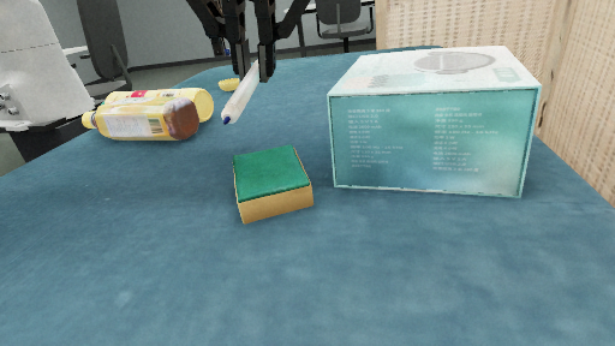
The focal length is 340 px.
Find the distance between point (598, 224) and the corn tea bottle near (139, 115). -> 52.6cm
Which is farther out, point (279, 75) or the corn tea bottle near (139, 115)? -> point (279, 75)
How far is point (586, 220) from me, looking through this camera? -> 24.5cm
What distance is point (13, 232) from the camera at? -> 33.6cm
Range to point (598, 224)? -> 24.0cm
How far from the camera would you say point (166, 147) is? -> 49.1cm
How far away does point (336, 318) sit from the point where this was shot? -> 20.0cm
